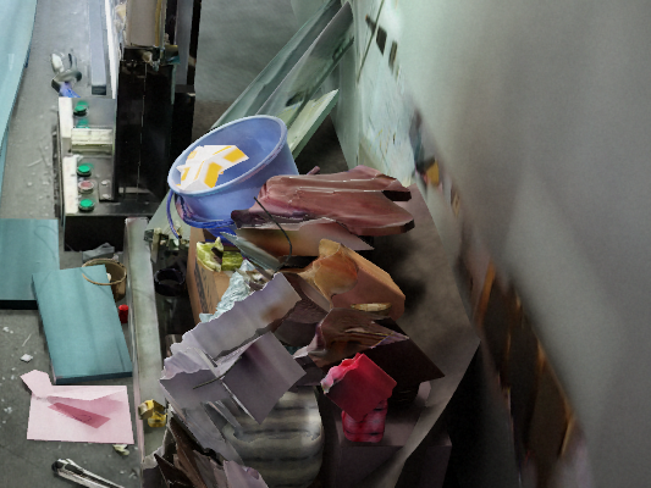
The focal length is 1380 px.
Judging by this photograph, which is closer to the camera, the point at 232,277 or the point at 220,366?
the point at 220,366

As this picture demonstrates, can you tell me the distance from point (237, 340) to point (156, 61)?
0.729m

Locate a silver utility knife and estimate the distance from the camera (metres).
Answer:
(93, 482), 2.037 metres

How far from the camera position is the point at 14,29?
3.130 meters

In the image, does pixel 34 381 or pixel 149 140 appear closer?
pixel 34 381

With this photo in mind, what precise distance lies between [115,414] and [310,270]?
407 millimetres

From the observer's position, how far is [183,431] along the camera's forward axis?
1835mm

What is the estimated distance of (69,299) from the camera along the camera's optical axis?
93.18 inches

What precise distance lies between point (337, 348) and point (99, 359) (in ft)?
1.833

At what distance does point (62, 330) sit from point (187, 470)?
0.515 m

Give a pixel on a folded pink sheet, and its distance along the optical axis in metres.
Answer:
[97, 425], 2.157 metres

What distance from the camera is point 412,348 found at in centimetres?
186.8

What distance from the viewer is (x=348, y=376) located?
1.790m

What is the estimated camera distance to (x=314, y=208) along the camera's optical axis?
81.95 inches

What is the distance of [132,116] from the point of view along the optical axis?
2.469 meters

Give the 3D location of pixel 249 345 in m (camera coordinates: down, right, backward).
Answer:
(0.132, -0.098, -1.784)

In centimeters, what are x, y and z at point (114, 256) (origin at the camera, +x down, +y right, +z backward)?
(2.4, -38.8, -252.7)

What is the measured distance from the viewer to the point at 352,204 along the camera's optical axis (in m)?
2.098

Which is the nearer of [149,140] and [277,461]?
[277,461]
